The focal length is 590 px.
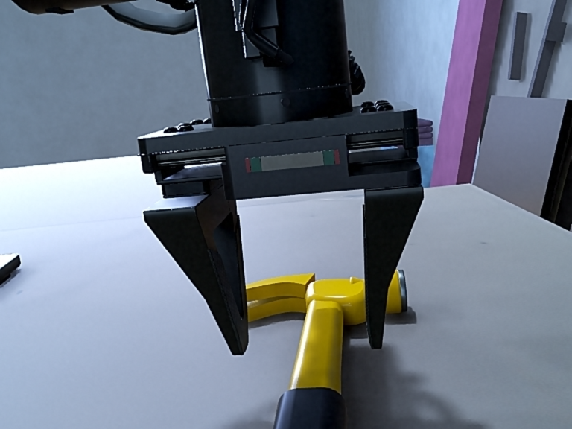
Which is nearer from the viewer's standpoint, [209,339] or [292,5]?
[292,5]

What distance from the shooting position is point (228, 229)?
27.0 centimetres

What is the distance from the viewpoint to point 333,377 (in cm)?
25.6

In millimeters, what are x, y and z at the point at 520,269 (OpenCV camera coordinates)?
(166, 39, 420)

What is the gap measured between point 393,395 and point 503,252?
0.23 meters

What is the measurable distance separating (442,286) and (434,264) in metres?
0.05

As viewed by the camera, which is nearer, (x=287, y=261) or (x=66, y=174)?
(x=287, y=261)

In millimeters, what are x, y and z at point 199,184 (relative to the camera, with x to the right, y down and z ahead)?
(-35, -12, 237)

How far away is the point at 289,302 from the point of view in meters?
0.38

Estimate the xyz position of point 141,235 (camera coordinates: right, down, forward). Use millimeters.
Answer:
(-153, 22, 627)

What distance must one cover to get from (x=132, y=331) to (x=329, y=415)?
0.622 ft

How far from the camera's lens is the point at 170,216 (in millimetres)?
218

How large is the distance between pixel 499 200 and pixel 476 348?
1.180 feet

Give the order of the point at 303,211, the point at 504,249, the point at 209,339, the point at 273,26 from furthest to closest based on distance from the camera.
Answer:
the point at 303,211 → the point at 504,249 → the point at 209,339 → the point at 273,26

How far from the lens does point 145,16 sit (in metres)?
0.27

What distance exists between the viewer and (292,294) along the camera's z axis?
1.226ft

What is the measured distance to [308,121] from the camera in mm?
206

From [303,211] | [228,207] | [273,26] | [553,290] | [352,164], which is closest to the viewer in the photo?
[273,26]

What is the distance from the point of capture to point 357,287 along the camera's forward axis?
35.2cm

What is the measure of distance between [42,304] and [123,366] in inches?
5.72

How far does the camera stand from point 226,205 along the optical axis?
261 millimetres

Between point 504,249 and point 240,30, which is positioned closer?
point 240,30

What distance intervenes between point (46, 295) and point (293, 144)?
1.075 feet
